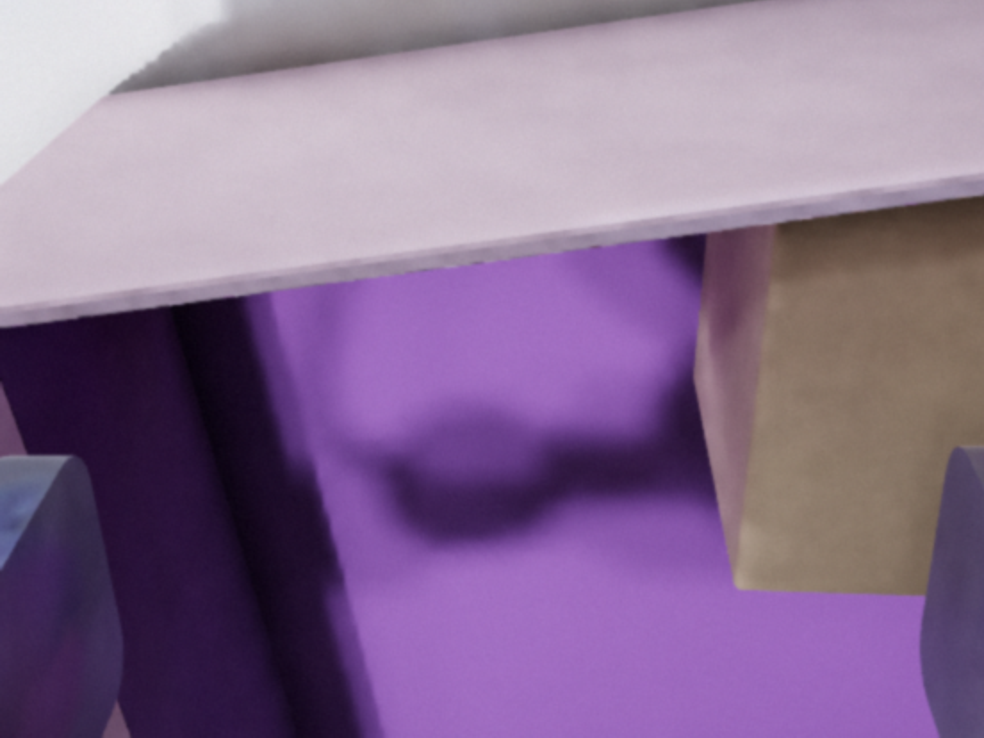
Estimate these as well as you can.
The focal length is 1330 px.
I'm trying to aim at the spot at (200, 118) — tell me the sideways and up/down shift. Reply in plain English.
The offset is 3.8 cm left and 1.1 cm up.

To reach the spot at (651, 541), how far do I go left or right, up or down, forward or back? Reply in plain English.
The move is 1.6 cm right, 5.9 cm down and 7.3 cm forward.

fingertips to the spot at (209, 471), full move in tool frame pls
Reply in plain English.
The hand-frame displacement from the fingertips to the spot at (209, 471) is 4.7 cm left, 4.5 cm down and 7.0 cm forward.

